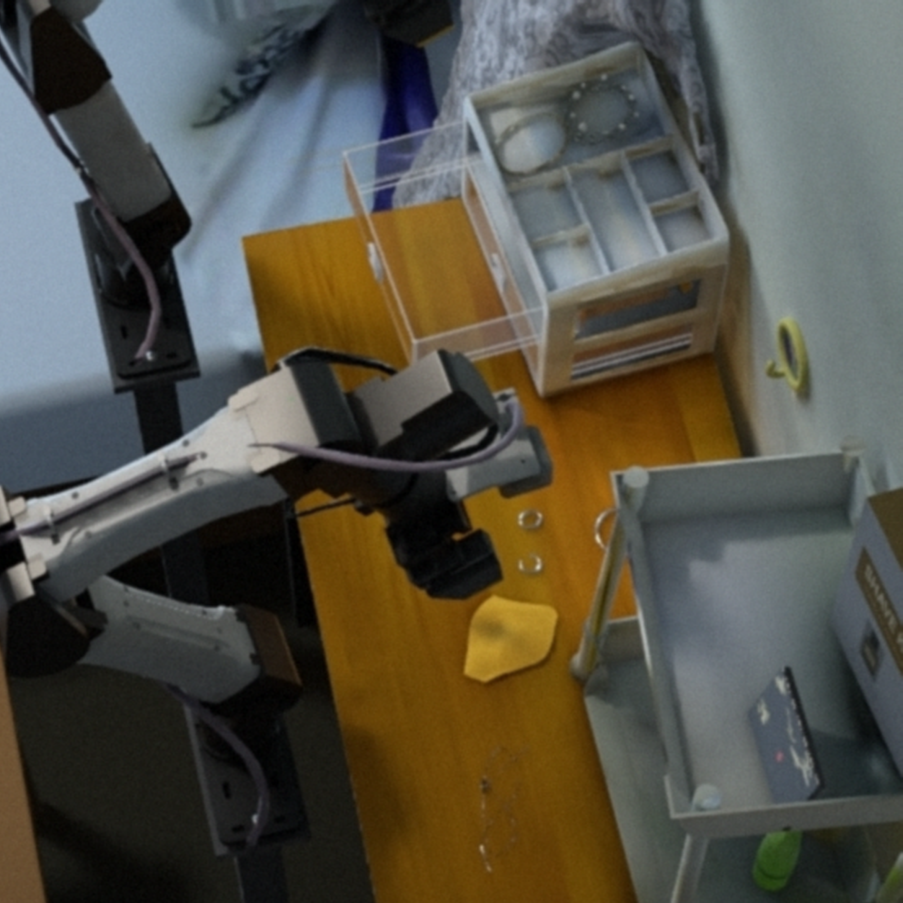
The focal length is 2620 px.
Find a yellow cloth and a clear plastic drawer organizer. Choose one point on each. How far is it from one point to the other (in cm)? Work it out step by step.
Yellow cloth: pixel (499, 641), depth ~ 221.2 cm
Clear plastic drawer organizer: pixel (480, 276), depth ~ 231.3 cm
Difference across the image ~ 31.6 cm
Depth difference = 231.3 - 221.2 = 10.1 cm
Distance = sqrt(difference across the image**2 + depth difference**2) = sqrt(31.6**2 + 10.1**2) = 33.2 cm
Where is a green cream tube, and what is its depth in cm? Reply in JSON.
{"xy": [778, 859], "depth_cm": 201.9}
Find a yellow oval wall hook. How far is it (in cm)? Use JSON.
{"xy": [796, 344], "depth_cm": 208.6}
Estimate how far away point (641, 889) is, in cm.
208.2
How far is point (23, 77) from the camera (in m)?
2.17
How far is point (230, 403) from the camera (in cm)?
179.2
